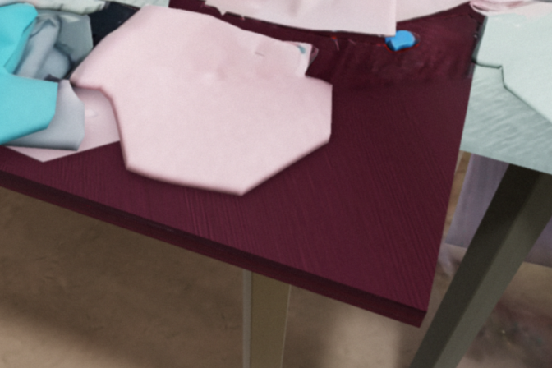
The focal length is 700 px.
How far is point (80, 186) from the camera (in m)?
0.64
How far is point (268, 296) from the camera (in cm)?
84.0
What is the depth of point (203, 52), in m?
0.72
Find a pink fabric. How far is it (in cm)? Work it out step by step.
Position in the image: (211, 108)
Endpoints: (74, 70), (330, 134)
Size in the image = √((330 − 74)² + (134 − 70)²) = 264 px
True size ≈ 26.1 cm
Distance from the camera = focal length × true size ÷ size in the image = 700 × 26.1 ÷ 264 = 69.2 cm
